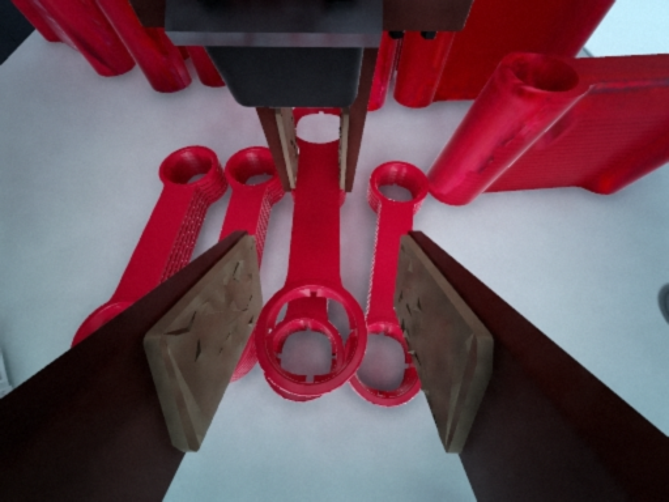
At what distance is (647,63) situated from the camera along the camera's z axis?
128 mm

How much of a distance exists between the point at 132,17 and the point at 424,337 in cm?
29.9

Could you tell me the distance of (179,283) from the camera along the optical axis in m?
0.04

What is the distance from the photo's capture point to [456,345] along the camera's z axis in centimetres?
3.4

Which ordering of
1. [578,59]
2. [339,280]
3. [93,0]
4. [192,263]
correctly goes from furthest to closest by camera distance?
[93,0], [578,59], [339,280], [192,263]

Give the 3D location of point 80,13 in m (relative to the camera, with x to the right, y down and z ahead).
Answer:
(-0.217, -0.203, 0.218)

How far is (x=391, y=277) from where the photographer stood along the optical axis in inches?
5.52

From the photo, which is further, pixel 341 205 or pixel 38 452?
pixel 341 205

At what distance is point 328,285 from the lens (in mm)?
97

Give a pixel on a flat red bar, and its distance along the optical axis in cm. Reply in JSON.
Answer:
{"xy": [315, 160], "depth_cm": 12.7}

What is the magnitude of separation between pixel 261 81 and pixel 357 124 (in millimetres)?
55

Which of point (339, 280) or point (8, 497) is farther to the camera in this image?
point (339, 280)

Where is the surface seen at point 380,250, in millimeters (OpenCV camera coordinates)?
(27, 0, 148)

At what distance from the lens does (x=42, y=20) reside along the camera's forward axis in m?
0.27

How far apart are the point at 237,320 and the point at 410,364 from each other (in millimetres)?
110

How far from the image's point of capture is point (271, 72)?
40 millimetres

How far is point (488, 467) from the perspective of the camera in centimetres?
3.1

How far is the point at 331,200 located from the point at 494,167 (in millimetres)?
107
